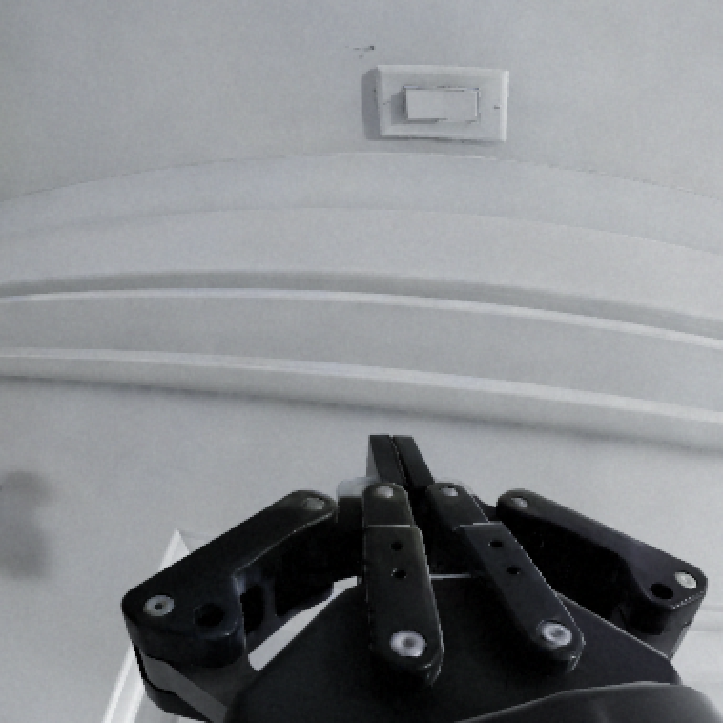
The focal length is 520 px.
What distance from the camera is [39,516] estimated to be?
1.077 feet

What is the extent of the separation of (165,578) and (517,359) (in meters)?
0.278

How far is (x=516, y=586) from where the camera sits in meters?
0.087

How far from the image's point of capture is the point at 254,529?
108 mm

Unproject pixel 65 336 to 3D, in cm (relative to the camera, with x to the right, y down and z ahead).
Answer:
(-25.3, -3.0, 40.0)

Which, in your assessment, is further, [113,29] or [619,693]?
[113,29]

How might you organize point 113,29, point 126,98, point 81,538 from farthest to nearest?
point 126,98 → point 113,29 → point 81,538

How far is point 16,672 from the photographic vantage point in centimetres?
24.1

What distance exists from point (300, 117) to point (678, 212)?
351 mm

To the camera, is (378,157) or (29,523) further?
(378,157)

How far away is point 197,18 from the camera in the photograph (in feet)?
1.307

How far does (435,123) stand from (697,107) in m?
0.240

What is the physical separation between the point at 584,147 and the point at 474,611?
45.7 cm

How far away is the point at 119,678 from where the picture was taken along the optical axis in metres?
0.243

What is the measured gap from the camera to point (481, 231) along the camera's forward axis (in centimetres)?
33.9

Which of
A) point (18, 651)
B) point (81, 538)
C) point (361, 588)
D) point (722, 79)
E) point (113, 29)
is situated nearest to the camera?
point (361, 588)

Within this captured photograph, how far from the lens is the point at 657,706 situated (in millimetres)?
39

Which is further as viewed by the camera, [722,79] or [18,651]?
[722,79]

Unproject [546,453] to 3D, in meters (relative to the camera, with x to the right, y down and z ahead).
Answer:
(0.127, 0.059, 0.337)

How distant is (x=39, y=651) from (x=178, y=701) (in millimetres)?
271

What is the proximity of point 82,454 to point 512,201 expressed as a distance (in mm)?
397

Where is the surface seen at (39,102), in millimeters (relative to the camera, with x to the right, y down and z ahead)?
(-355, -316, 470)

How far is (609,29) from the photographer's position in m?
0.343
